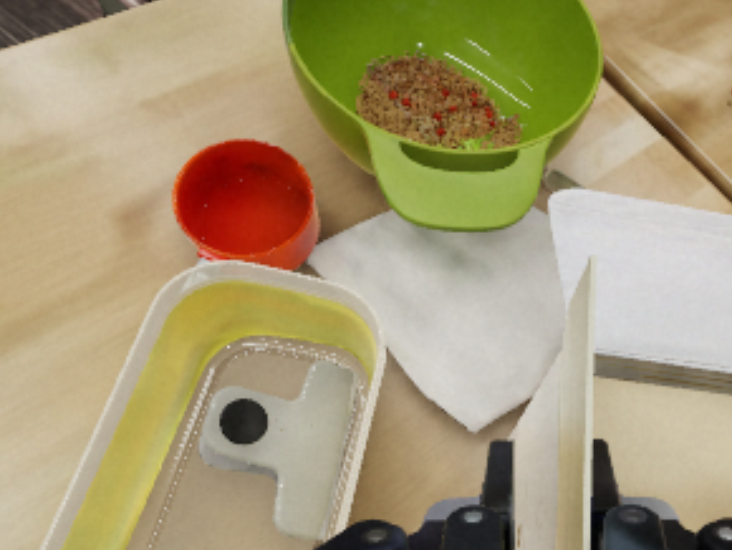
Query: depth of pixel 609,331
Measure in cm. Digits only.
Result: 22.1
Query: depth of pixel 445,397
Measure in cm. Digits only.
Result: 35.6
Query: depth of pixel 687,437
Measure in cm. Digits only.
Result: 20.4
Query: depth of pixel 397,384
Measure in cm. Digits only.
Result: 37.3
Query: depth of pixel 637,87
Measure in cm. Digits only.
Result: 50.0
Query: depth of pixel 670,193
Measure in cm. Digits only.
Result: 44.7
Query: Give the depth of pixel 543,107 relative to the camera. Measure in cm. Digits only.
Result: 44.8
